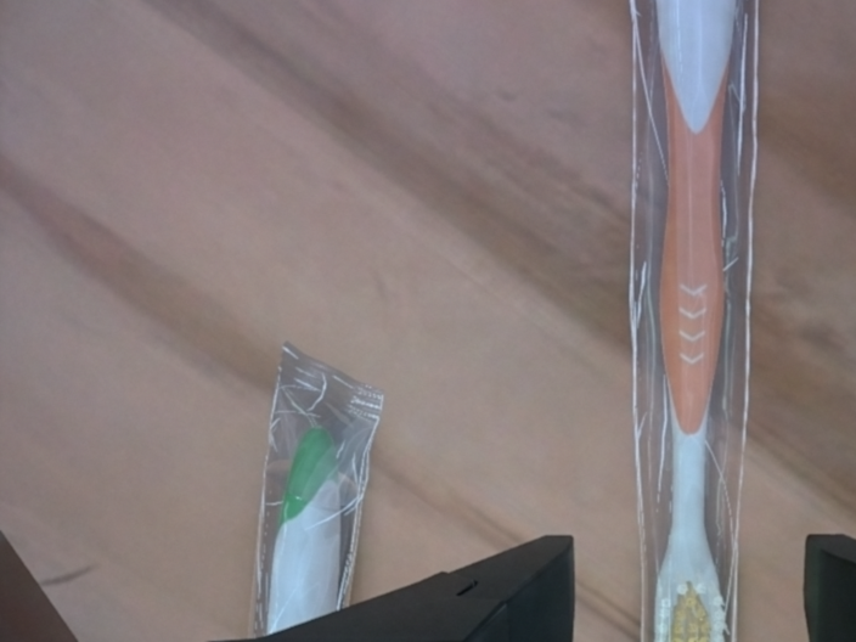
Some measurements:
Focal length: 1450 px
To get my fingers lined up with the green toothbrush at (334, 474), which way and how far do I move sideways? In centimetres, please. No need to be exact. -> That's 6 cm to the left.
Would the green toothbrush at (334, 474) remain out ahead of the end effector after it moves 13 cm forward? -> No
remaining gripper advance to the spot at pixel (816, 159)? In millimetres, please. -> 73 mm more.
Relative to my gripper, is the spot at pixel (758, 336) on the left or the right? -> It's right for the spot at pixel (758, 336).
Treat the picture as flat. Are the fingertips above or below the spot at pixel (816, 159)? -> In the picture, the fingertips are below the spot at pixel (816, 159).
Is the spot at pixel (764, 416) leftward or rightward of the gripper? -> Pretty sure it's right.
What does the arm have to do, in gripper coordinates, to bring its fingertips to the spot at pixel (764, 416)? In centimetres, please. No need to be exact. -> Move the gripper 2 cm to the right, 1 cm down and 7 cm forward.
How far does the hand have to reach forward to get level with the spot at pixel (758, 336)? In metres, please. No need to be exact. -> Approx. 0.07 m.
